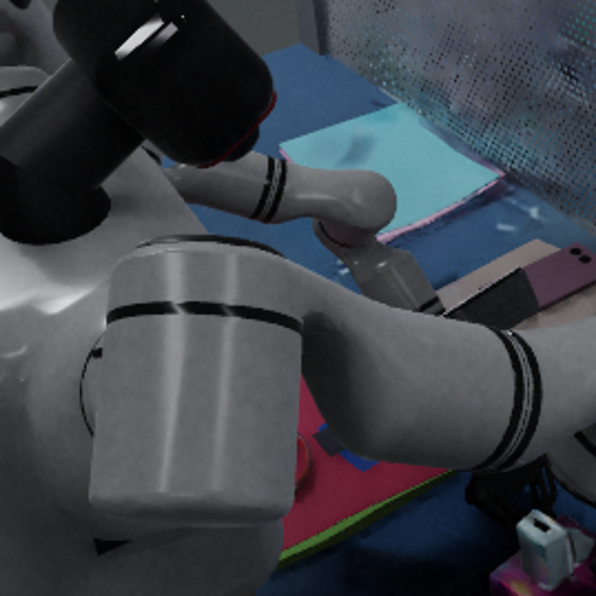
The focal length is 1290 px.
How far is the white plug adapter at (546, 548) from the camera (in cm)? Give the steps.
Real span ≈ 6.0 cm
Edge pixels: (542, 512), (551, 584)
Apparent span = √((551 − 542)² + (584 − 512)²) = 73 px
Depth = focal length × real span ÷ apparent span = 1290 × 6.0 ÷ 73 = 106.0 cm
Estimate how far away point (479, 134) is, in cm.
167.8
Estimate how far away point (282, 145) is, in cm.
174.7
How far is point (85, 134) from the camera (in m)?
0.685
